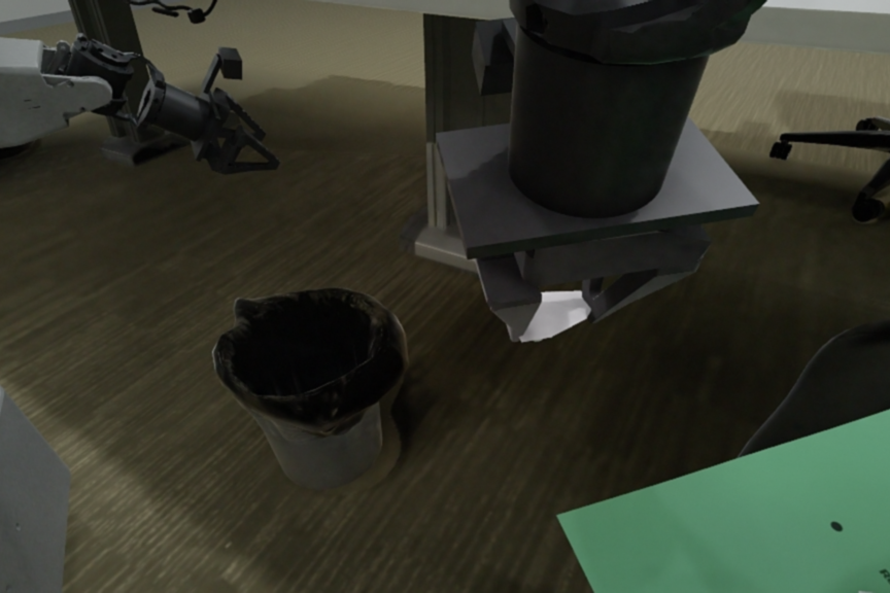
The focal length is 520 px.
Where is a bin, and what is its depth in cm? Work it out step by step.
Pixel: (344, 341)
Opposite edges: (277, 459), (334, 287)
Apparent span = √((334 − 277)² + (459 − 287)²) = 181 px
Real span ≈ 27.7 cm
Depth = focal length × real span / apparent span = 520 × 27.7 / 181 = 79.6 cm
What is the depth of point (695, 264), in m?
0.200
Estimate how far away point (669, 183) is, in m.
0.186
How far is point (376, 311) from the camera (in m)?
0.788
